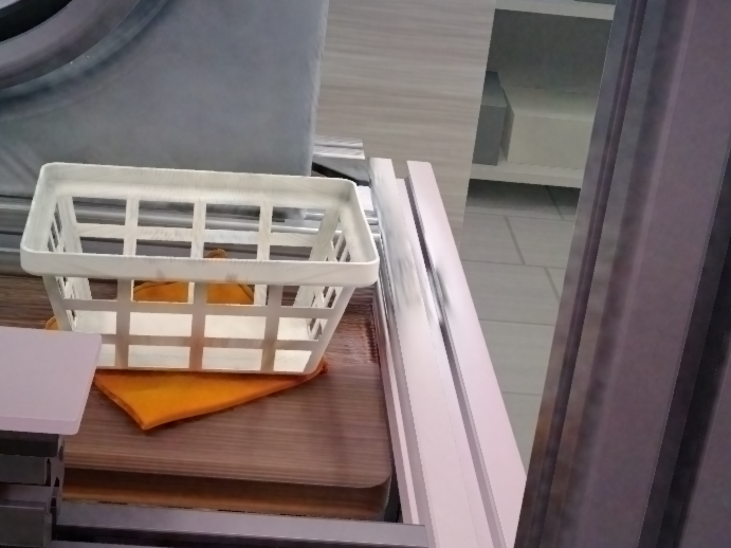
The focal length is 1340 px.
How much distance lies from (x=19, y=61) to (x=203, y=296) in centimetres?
15.3

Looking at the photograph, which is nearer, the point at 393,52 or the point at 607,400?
the point at 607,400

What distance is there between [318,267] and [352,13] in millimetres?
506

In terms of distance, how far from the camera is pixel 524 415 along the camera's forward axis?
2.392 meters

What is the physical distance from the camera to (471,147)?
41.94 inches

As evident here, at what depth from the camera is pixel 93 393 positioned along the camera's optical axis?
577 mm

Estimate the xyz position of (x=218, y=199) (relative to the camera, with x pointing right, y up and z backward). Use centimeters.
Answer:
(-6.9, 3.5, -63.0)

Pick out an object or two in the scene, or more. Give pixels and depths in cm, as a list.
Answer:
- white plastic basket (177, 340): 57.3 cm

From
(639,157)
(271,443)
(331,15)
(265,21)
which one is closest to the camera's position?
(639,157)

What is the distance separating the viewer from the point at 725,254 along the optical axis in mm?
255

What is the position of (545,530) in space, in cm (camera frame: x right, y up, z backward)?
(3.8, -5.4, -28.0)

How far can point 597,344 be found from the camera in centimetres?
25.2

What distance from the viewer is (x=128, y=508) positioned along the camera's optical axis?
0.439 metres

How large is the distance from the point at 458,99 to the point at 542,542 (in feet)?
2.596

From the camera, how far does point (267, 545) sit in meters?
0.434

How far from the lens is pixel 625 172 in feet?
0.793

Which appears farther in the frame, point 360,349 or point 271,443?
point 360,349

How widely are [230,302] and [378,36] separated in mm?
430
